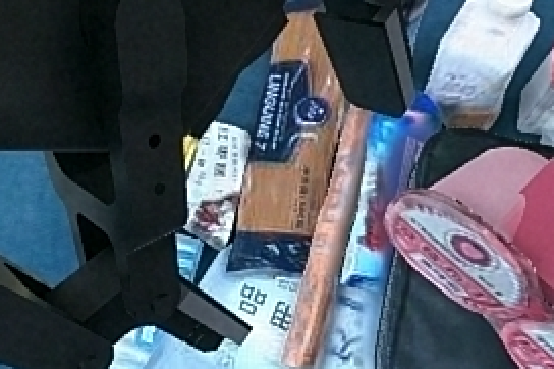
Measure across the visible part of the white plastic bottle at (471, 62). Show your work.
Actual size ≈ 5.5 cm
Edge pixels: (440, 48), (508, 79)
Apparent size = √((508 - 440)² + (79 - 48)²) = 75 px
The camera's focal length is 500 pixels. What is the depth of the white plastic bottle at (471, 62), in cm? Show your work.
Depth = focal length × actual size / apparent size = 500 × 5.5 / 75 = 36.7 cm
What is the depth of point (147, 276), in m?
0.102
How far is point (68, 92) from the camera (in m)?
0.075
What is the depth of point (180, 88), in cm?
8.0
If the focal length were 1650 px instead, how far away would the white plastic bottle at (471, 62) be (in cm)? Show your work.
Depth = focal length × actual size / apparent size = 1650 × 5.5 / 75 = 121.0 cm
